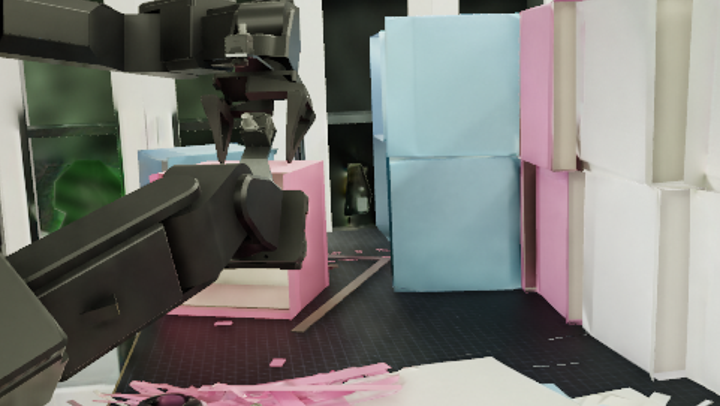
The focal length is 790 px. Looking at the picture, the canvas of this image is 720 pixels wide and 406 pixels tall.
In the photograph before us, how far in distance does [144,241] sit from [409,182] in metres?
0.428

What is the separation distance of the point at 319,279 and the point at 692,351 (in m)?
0.438

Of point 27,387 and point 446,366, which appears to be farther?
point 446,366

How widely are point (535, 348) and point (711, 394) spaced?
16.2 cm

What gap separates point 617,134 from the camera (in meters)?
0.674

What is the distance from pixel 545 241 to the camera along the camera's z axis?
855 millimetres

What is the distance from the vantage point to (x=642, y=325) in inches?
25.60

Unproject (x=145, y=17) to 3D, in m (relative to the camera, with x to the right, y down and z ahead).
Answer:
(-0.314, -0.273, 1.157)

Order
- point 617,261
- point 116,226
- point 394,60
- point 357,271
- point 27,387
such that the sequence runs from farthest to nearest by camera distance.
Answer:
1. point 357,271
2. point 394,60
3. point 617,261
4. point 116,226
5. point 27,387

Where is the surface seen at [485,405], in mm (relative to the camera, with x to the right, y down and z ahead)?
(93, 149, 577)

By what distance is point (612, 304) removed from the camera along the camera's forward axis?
2.291 feet

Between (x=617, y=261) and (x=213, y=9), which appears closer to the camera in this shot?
(x=617, y=261)

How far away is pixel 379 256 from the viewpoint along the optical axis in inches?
43.82

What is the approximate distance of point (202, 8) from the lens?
1101 mm

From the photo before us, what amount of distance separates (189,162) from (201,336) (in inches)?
13.01

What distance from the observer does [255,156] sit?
0.720 meters

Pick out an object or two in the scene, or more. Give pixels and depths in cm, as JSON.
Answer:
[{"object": "light blue box", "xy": [428, 102], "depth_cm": 88.9}]

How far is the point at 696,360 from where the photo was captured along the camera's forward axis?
0.622 metres
